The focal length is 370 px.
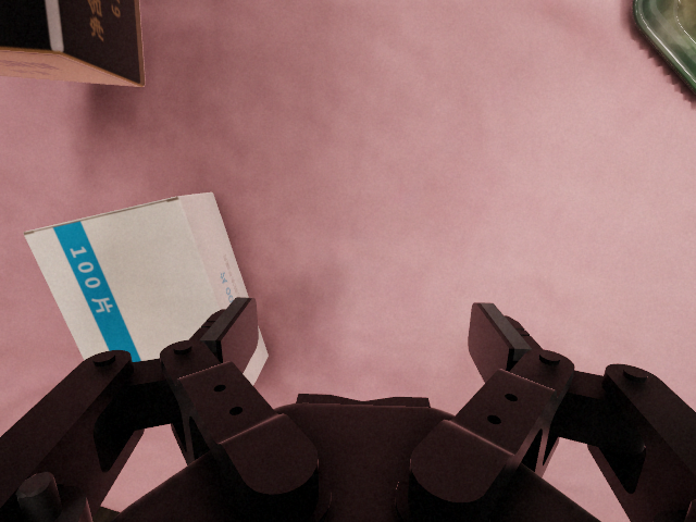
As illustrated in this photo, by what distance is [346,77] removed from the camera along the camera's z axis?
22.6 centimetres

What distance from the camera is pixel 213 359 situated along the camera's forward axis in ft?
0.323

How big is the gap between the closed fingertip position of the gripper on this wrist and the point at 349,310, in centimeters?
10.9

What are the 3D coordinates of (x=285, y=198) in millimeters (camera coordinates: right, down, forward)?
(-42, -42, 245)

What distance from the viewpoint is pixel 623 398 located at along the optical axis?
3.39 inches

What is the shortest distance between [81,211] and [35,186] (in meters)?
0.033

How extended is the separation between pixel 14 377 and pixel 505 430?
364 mm

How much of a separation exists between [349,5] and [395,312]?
0.640ft

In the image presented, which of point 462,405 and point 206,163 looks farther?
point 462,405

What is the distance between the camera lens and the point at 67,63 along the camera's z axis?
0.454 feet

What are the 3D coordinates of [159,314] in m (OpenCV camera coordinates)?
(-0.110, 0.032, 0.215)

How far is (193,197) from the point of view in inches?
8.46

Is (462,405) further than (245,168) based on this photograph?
Yes

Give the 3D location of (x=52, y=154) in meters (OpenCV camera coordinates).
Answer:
(-0.196, -0.070, 0.244)

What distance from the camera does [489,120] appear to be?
22.9 cm

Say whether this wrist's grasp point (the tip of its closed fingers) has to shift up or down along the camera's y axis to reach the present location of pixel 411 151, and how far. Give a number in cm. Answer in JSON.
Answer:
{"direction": "up", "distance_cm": 9.3}

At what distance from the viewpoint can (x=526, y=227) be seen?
0.243 meters

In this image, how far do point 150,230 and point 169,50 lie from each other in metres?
0.115

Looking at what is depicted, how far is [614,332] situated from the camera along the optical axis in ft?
0.844

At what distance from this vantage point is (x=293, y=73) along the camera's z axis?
0.227 m

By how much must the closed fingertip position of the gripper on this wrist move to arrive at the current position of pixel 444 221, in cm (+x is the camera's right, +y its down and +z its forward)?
(5.8, -4.9, 9.1)

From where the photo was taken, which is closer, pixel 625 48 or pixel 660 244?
pixel 625 48

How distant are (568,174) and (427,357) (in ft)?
0.503

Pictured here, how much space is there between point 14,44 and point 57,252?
121mm

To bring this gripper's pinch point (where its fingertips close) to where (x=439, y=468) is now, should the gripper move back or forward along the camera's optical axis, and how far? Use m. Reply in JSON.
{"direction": "back", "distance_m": 0.096}
